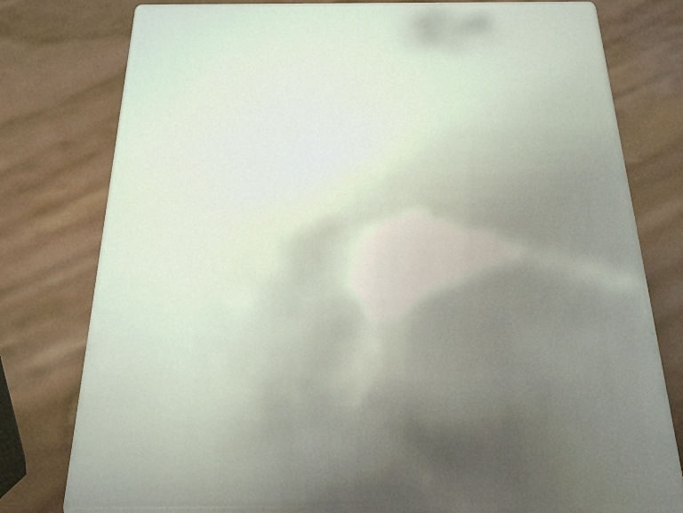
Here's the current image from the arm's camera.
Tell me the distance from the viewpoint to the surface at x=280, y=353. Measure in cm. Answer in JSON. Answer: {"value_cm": 5.8}
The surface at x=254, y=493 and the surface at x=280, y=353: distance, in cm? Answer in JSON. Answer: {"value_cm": 1.2}
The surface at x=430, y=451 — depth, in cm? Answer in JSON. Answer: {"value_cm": 5.5}
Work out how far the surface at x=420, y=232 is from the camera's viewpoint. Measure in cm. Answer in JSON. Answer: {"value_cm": 6.3}
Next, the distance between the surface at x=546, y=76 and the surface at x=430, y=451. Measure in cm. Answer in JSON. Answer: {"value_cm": 4.1}
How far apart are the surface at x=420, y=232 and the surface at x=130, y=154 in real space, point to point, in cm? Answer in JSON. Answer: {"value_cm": 3.0}
